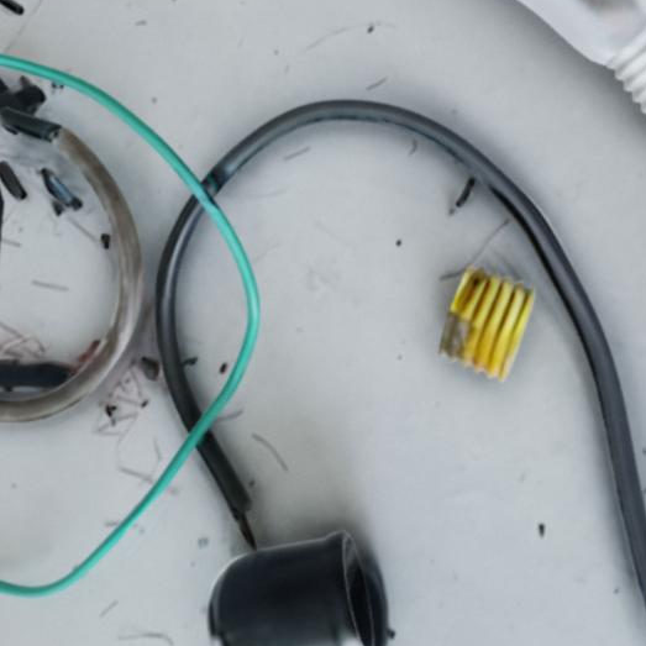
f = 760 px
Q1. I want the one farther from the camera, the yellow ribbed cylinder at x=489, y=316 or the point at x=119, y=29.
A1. point at x=119, y=29

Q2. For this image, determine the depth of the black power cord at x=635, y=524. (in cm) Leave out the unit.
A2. 19.8

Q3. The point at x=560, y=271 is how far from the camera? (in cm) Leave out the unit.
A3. 20.9

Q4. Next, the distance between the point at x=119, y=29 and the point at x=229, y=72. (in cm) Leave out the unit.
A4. 4.4

